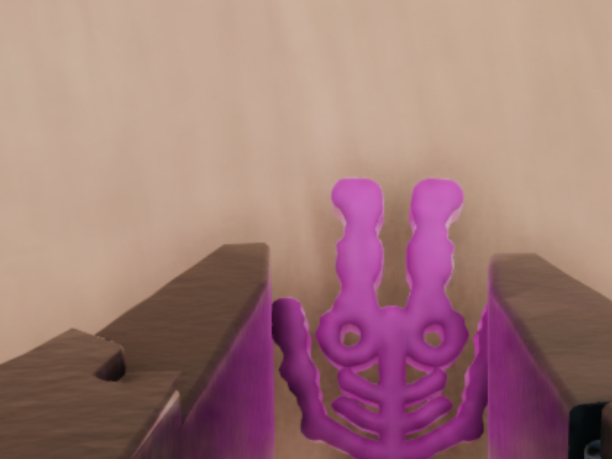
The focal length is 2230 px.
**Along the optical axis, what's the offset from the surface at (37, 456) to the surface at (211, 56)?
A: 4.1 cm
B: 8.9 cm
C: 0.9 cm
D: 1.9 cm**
B: 8.9 cm

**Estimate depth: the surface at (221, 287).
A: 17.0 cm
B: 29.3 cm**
A: 17.0 cm

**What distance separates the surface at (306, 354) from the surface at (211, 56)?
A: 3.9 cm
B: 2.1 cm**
A: 3.9 cm

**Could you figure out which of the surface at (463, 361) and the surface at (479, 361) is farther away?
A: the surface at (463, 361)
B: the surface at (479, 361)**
A: the surface at (463, 361)

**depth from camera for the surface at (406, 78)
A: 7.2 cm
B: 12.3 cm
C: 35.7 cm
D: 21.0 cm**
D: 21.0 cm

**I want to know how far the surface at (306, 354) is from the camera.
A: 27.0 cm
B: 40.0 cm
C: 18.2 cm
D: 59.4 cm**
C: 18.2 cm

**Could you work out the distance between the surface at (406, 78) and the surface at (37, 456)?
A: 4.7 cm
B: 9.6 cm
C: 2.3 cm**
B: 9.6 cm

